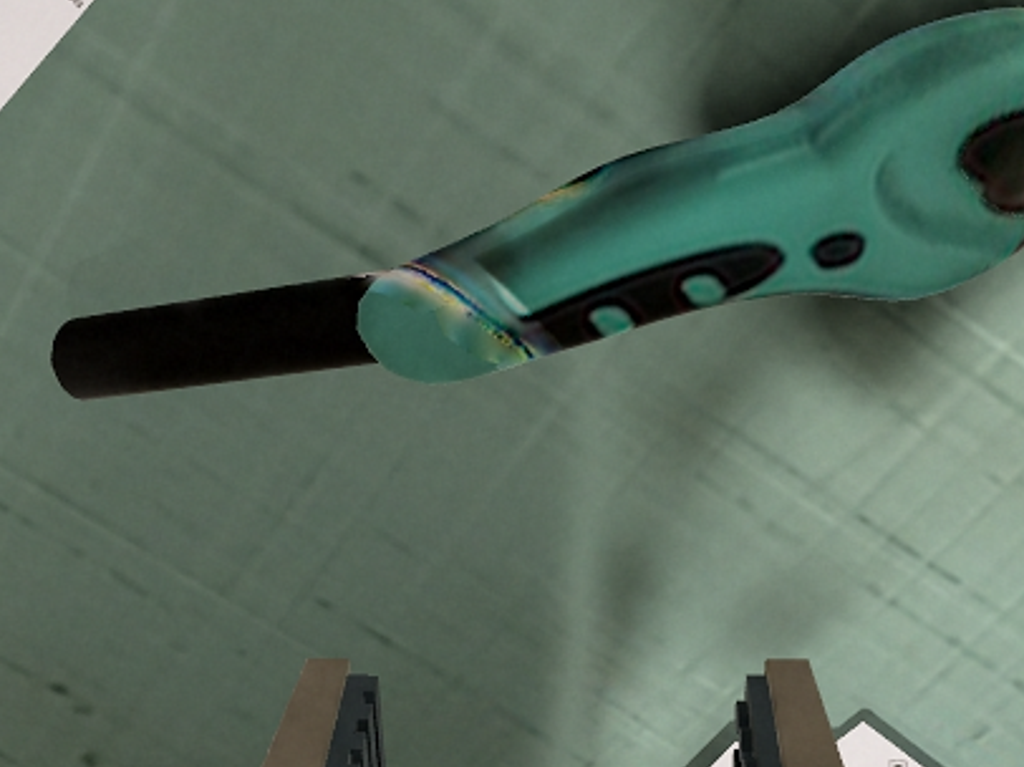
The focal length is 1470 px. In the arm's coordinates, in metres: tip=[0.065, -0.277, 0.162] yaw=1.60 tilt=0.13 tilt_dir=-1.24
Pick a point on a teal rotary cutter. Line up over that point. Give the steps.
Teal rotary cutter: at (889, 155)
Spot straight below the gripper: (656, 278)
Offset right in the picture ~ 0.037 m
Offset up in the picture ~ 0.022 m
Picture right, in the arm's axes = (cos(yaw), sin(yaw)) = (cos(1.60), sin(1.60)) = (-0.029, 1.000)
Picture up, in the arm's axes = (-sin(yaw), cos(yaw)) = (-1.000, -0.029)
Move = offset right * picture right + offset up * picture up = 0.037 * (-0.029, 1.000) + 0.022 * (-1.000, -0.029) = (-0.023, 0.036) m
Goal = tip + move = (0.065, -0.277) + (-0.023, 0.036) = (0.042, -0.241) m
Length of the move = sqrt((-0.023)**2 + 0.036**2) = 0.043 m
Lined up already (within 0.02 m)? 0.043 >= 0.02, so no
